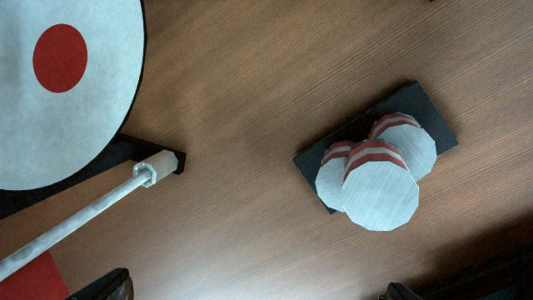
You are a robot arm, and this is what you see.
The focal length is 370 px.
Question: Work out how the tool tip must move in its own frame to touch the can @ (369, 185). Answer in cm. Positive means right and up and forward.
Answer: +5.6, -2.6, +10.7

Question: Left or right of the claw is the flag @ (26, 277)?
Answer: left

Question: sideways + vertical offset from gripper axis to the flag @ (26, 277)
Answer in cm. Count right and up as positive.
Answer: -13.1, -7.0

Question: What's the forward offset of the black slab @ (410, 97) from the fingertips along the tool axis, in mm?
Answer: 210

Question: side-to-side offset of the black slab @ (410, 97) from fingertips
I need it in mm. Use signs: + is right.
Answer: +110

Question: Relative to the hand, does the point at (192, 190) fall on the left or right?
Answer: left

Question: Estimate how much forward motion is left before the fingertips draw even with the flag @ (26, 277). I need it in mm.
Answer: 80

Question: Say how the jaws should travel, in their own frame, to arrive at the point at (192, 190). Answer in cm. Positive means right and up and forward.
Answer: -7.8, -11.0, +24.8

